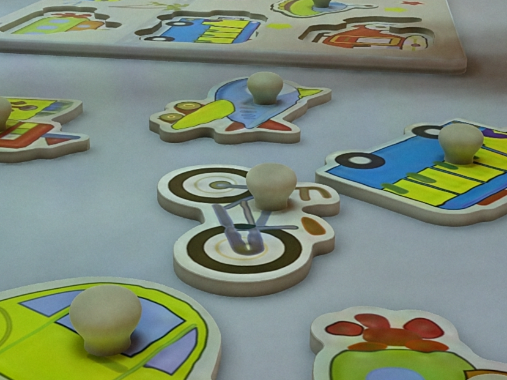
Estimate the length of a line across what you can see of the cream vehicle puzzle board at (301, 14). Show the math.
True size ≈ 22.1 cm
Edge pixels: (38, 1), (454, 22)
Size in pixels = sqrt((454 - 38)^2 + (22 - 1)^2) = 417 px
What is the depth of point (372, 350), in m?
0.152
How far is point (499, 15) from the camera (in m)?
0.482
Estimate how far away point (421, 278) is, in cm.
18.5
